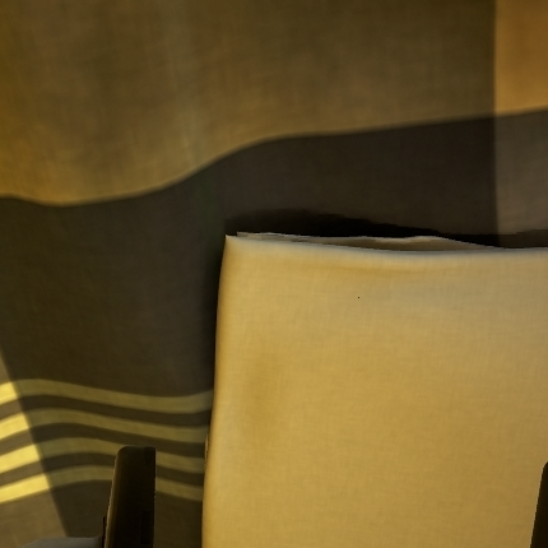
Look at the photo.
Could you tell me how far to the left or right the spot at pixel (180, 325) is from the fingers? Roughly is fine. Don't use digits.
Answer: Left by three centimetres
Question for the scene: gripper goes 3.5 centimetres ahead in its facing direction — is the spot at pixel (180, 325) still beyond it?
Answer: Yes
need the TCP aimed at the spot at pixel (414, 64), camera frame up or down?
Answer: Up
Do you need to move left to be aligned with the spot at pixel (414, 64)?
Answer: No
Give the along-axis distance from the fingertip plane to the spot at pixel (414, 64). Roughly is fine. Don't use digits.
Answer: Eight centimetres
